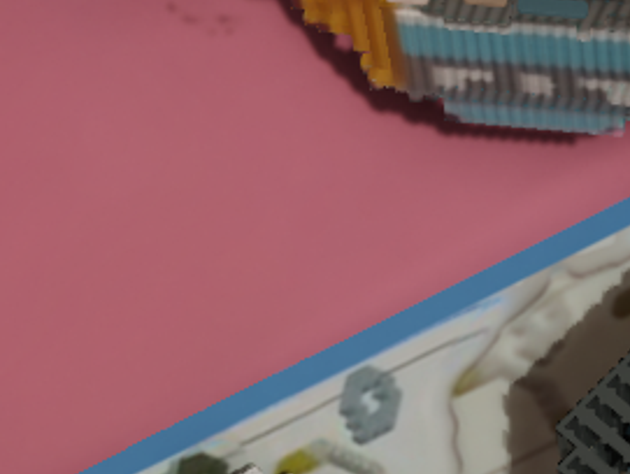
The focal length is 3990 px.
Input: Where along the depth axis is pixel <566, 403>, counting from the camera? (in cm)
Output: I'd say 102.1 centimetres.
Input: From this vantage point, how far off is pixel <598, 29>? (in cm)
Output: Pixel <598, 29> sits about 100.4 centimetres away.
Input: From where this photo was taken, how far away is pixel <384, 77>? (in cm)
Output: Pixel <384, 77> sits about 105.0 centimetres away.
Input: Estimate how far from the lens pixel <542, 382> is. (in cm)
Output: Looks like 102.4 centimetres.
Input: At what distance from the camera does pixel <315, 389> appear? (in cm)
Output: It's 103.0 centimetres away.
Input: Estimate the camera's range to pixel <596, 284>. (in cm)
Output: It's about 103.4 centimetres away.
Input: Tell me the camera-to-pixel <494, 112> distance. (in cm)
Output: Depth: 105.0 centimetres.
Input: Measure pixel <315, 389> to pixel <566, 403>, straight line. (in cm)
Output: About 6.5 centimetres apart.
